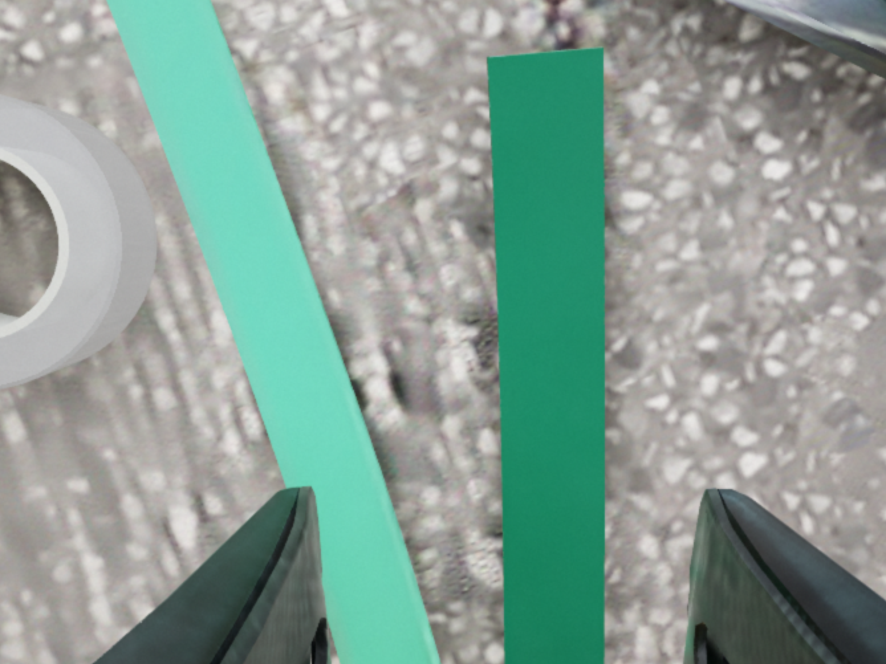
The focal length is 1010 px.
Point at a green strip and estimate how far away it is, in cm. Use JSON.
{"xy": [561, 602], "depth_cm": 15.9}
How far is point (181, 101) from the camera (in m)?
0.154
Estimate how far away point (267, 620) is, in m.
0.067
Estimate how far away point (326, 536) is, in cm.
15.5
